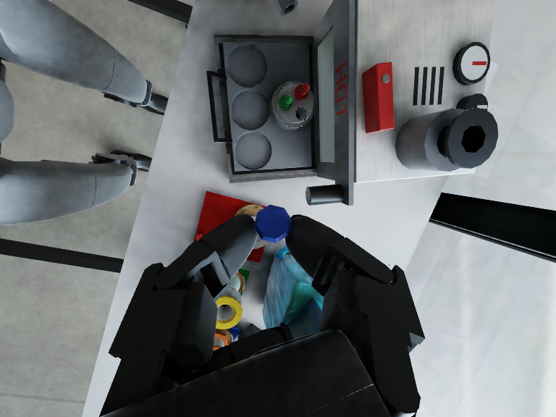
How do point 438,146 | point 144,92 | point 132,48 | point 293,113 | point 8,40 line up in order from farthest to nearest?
1. point 132,48
2. point 144,92
3. point 8,40
4. point 293,113
5. point 438,146

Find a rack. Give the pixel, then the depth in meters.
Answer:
[262, 122], 0.269 meters

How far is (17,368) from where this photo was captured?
103.1 centimetres

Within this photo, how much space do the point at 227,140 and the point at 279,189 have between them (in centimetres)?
9.6

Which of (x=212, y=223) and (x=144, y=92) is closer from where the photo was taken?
(x=212, y=223)

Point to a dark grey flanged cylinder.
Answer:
(427,145)

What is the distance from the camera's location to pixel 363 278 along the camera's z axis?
90 mm

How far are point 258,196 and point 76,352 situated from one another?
132.6cm

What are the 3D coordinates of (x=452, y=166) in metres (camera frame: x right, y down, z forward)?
(0.135, -0.032, 0.184)

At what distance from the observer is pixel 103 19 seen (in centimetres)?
83.7

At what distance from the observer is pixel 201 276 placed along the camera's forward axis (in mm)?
119

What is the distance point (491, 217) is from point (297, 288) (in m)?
0.274

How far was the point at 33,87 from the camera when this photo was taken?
0.843 m

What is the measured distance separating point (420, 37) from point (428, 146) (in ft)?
0.311

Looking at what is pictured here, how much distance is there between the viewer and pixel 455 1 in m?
0.192

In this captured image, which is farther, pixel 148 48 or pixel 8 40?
pixel 148 48

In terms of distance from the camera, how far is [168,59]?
0.896 meters

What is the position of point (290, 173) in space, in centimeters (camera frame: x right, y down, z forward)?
(1.5, -4.2, 28.6)

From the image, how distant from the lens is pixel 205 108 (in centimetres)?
28.2
